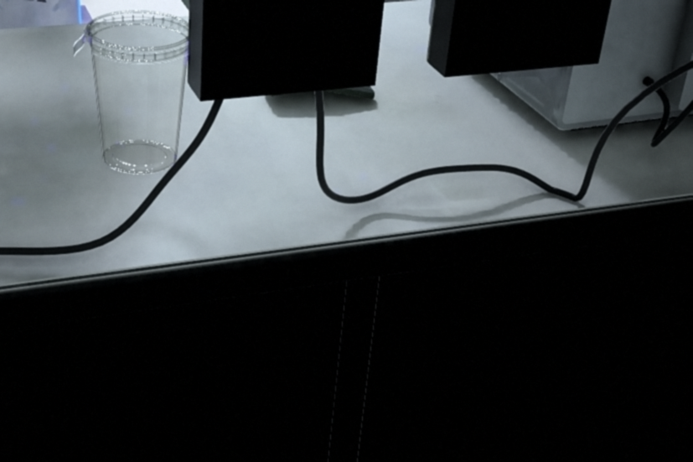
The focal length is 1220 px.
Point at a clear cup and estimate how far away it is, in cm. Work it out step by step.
Location: (125, 52)
Edges: (125, 172), (132, 10)
Span in pixels = sqrt((132 - 125)^2 + (172 - 10)^2) = 162 px
Actual span: about 15.6 cm
Distance from the camera = focal length * actual span / span in pixels = 1220 * 15.6 / 162 = 117.5 cm
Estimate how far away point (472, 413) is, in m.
1.232
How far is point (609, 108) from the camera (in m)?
1.274
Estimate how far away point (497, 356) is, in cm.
120.3
